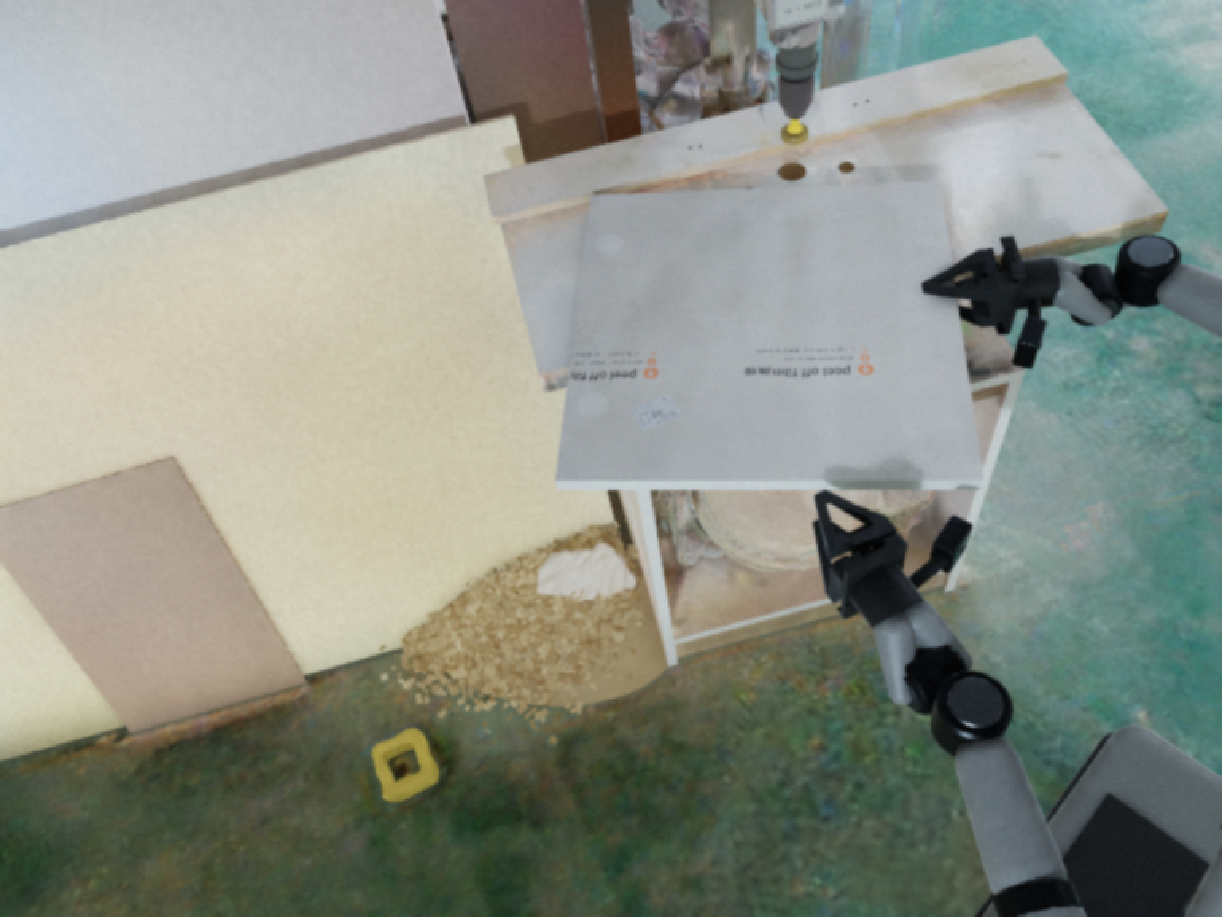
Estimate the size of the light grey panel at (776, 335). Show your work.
Physical size: about 44.2 cm
Endpoints: (572, 335), (962, 335)
Size in the image = 962 - 572 = 390 px
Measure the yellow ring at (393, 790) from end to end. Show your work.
Physical size: about 10.7 cm
Endpoints: (390, 738), (417, 792)
Size in the image = sqrt((417 - 390)^2 + (792 - 738)^2) = 60 px
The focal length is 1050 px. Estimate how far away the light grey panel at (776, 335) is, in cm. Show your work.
Depth = focal length * physical size / size in the image = 1050 * 44.2 / 390 = 119.0 cm
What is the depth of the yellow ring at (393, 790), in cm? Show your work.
Depth = focal length * physical size / size in the image = 1050 * 10.7 / 60 = 187.2 cm
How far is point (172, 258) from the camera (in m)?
1.494
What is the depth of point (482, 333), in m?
1.658
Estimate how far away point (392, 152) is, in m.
1.476
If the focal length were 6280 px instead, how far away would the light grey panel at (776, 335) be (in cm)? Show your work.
Depth = focal length * physical size / size in the image = 6280 * 44.2 / 390 = 711.7 cm
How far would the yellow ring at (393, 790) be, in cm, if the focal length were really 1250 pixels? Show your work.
Depth = focal length * physical size / size in the image = 1250 * 10.7 / 60 = 222.9 cm
